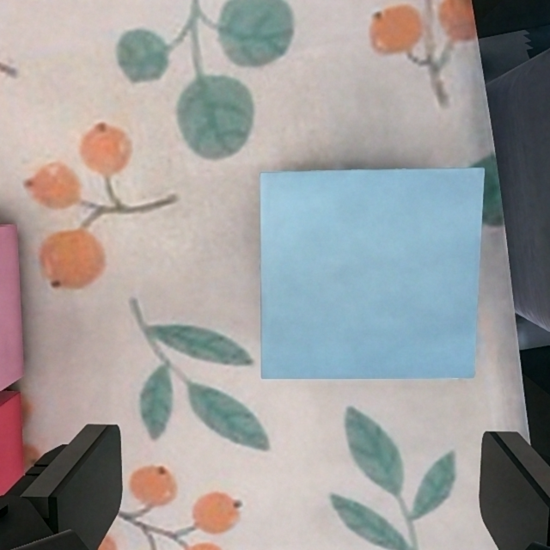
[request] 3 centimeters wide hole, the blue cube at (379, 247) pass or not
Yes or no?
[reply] No
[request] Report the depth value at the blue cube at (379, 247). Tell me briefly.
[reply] The range from the camera to the blue cube at (379, 247) is 7.5 inches.
